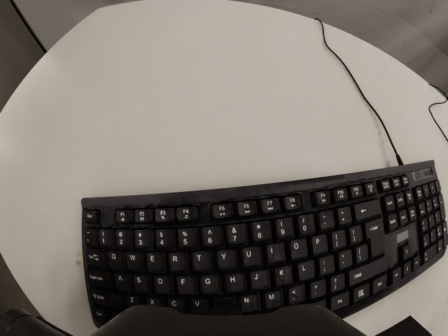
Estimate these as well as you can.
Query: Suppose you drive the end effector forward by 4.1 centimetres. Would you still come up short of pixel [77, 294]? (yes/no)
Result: No
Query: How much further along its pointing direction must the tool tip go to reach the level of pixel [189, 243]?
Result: Approx. 2.6 centimetres
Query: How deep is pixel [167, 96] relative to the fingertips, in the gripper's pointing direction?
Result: Approx. 12.1 centimetres
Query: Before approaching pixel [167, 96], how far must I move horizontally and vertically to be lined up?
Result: Left by 7.2 centimetres and up by 18.2 centimetres
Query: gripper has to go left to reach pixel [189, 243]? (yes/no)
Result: Yes
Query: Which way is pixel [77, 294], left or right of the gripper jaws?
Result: Left
